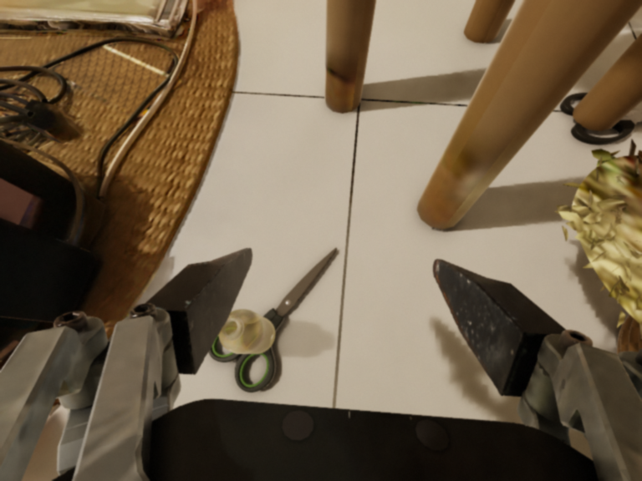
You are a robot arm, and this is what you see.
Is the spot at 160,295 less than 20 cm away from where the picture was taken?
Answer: yep
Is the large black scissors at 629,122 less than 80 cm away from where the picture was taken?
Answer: yep
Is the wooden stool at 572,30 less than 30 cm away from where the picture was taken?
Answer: yep
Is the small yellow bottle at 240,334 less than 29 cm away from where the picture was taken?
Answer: yep
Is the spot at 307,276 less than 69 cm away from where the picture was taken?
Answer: yep
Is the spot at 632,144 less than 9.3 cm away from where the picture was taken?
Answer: nope
